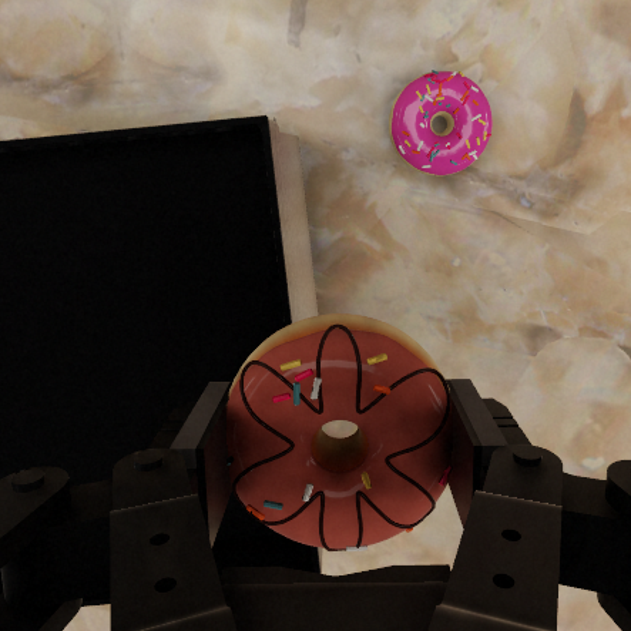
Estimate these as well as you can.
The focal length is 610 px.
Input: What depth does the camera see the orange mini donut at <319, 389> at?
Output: 13.2 centimetres
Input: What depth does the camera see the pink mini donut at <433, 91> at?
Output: 30.6 centimetres
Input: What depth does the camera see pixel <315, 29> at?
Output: 32.1 centimetres
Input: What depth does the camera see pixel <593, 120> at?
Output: 32.8 centimetres
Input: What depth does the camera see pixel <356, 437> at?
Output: 14.8 centimetres
